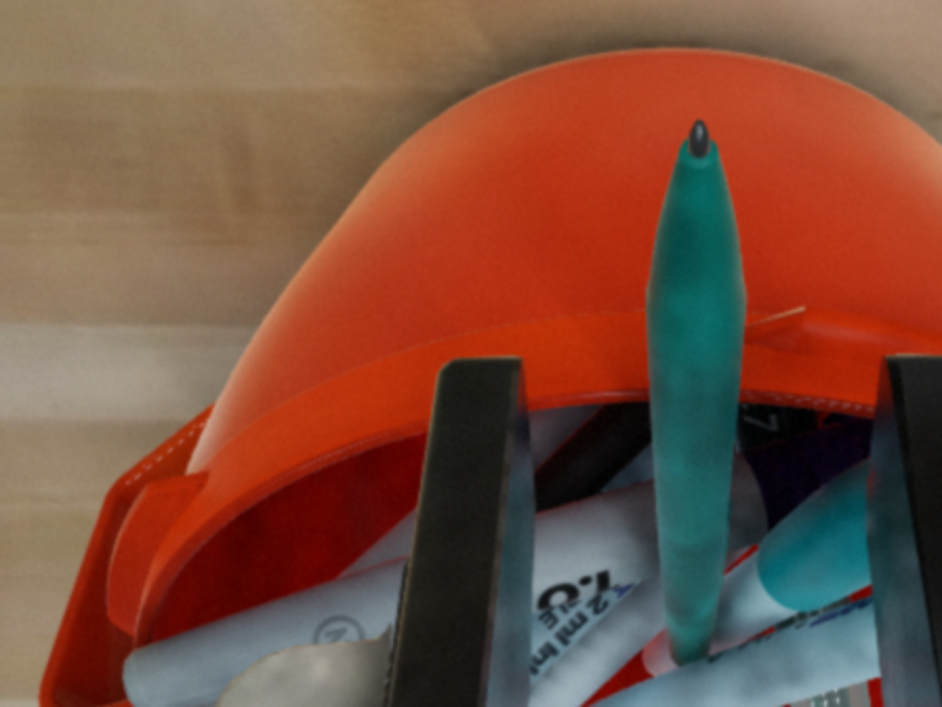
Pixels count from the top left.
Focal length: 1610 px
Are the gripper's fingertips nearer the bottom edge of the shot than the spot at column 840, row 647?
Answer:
no
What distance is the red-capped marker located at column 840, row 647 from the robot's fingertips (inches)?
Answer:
2.8 inches
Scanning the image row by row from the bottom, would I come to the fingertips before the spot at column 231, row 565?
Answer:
no
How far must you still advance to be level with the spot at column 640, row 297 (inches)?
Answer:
1.3 inches
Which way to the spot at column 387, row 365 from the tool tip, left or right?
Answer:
left
